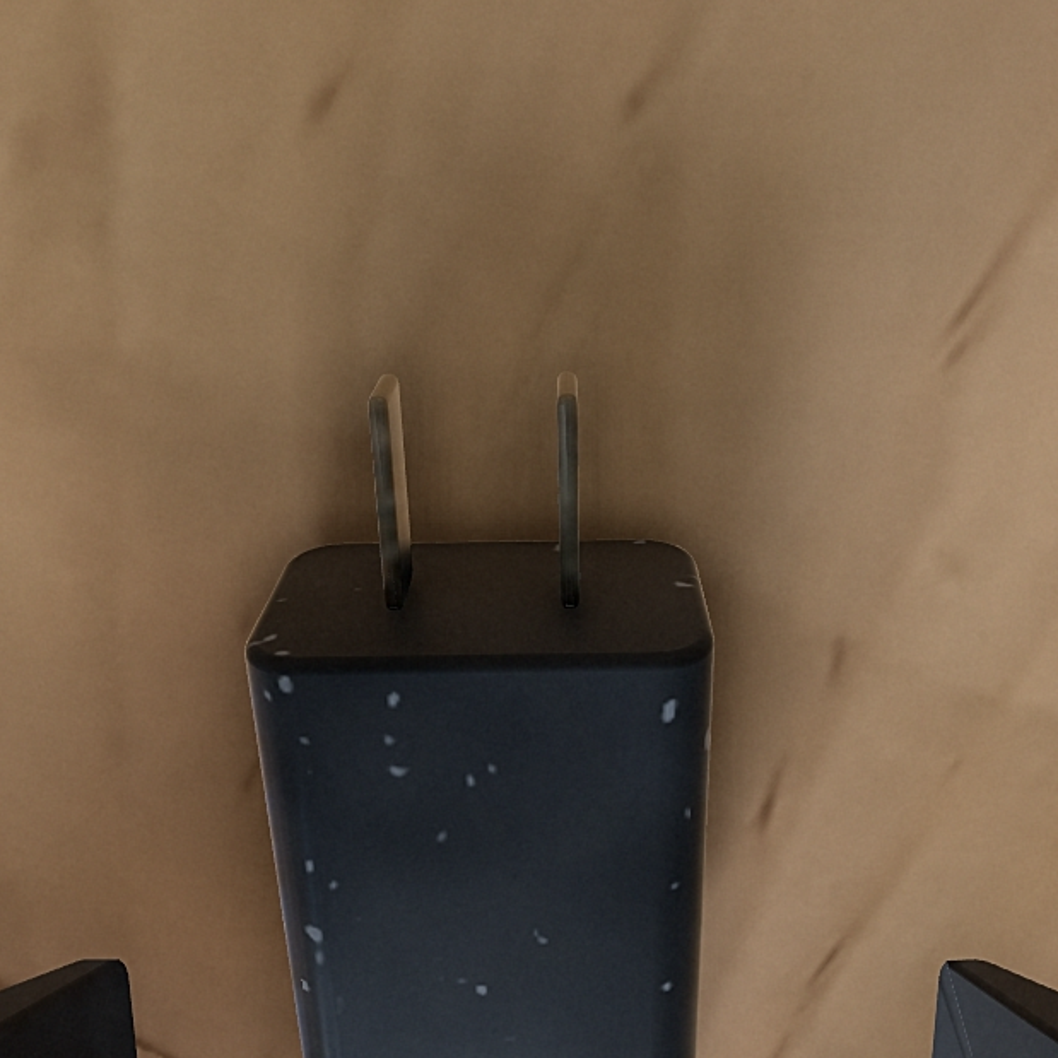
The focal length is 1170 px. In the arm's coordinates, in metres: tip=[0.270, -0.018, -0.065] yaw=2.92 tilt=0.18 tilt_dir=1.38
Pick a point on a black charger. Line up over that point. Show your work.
Black charger: at (462, 822)
Going straight down, the gripper lands at: (537, 934)
Gap right in the image ≈ -0.005 m
Gap up in the image ≈ 0.010 m
Image right, in the arm's axes = (cos(yaw), sin(yaw)) = (cos(2.92), sin(2.92)) = (-0.976, 0.220)
Image up, in the arm's axes = (-sin(yaw), cos(yaw)) = (-0.220, -0.976)
Move = gap right × image right + gap up × image up = -0.005 × (-0.976, 0.220) + 0.010 × (-0.220, -0.976) = (0.003, -0.011) m
Target = tip + move = (0.270, -0.018) + (0.003, -0.011) = (0.273, -0.029) m
Distance to move = √(0.003² + (-0.011)²) = 0.011 m
Lined up to begin with (within 0.02 m)? 0.011 < 0.02, so yes
